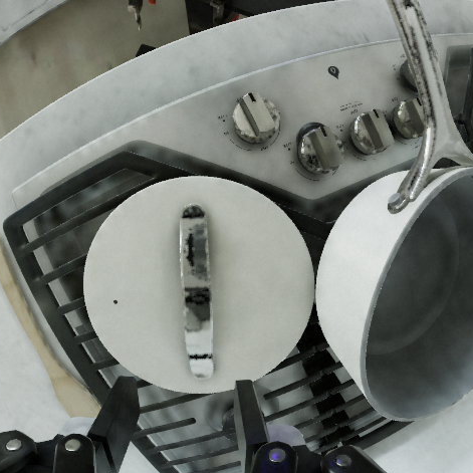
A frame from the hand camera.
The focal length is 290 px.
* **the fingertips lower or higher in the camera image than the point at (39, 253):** lower
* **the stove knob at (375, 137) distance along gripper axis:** 14.5 centimetres
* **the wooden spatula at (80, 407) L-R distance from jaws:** left 16.8 centimetres
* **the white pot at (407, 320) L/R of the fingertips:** right
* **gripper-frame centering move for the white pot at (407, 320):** right 22.4 centimetres, then down 4.8 centimetres
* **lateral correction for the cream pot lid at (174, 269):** left
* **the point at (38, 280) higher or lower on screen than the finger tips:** higher
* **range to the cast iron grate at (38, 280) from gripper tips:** 21.3 centimetres
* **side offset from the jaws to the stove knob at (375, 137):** right 16.5 centimetres
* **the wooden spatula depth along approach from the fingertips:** 18.4 centimetres
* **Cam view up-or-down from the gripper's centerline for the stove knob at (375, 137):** up
